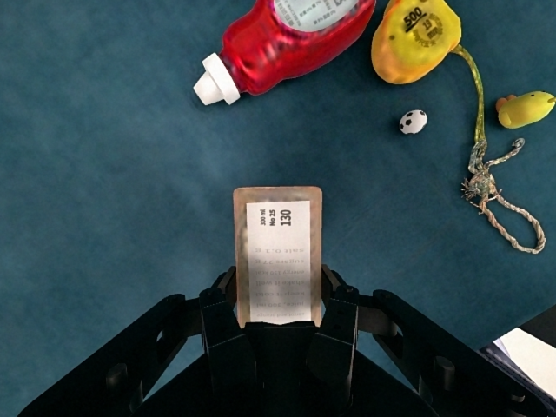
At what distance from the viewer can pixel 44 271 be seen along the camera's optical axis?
8.10 inches

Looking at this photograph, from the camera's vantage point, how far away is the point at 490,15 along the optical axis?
19.4 centimetres

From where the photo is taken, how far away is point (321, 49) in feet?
0.52

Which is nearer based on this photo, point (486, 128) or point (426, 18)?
point (426, 18)

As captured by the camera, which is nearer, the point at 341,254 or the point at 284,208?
the point at 284,208

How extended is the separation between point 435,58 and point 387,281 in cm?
23.2

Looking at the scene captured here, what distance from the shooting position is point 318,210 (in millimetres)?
119

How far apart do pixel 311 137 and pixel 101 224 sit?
26.0cm

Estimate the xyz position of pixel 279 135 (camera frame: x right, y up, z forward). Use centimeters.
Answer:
(0.1, 8.3, 19.9)

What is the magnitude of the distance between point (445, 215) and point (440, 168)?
0.178ft

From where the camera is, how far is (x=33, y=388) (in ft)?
0.71

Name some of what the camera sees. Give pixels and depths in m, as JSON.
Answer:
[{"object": "small white ball", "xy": [413, 121], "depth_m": 0.180}, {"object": "yellow tape measure", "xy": [411, 31], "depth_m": 0.159}, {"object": "small yellow toy", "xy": [516, 109], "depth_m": 0.180}, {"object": "knotted rope", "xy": [479, 179], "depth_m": 0.195}]

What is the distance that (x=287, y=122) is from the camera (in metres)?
0.20

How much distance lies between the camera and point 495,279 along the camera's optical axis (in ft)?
0.70

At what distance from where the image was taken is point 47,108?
0.19m

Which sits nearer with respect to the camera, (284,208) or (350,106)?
(284,208)

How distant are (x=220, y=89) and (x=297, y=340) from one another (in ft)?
0.64

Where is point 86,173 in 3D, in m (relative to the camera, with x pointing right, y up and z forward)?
(-0.216, 0.040, 0.199)
